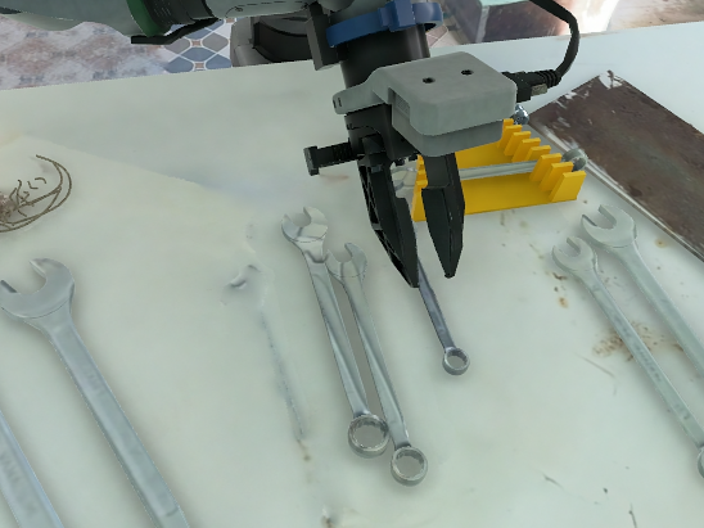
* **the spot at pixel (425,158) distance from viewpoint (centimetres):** 42.0
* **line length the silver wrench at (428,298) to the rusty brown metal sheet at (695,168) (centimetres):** 22.9
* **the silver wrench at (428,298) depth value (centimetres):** 42.5
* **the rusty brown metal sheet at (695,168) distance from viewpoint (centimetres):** 50.8
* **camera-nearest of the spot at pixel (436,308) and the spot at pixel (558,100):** spot at pixel (436,308)
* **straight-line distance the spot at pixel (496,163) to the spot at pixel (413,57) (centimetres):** 15.0
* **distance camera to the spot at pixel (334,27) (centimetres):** 36.9
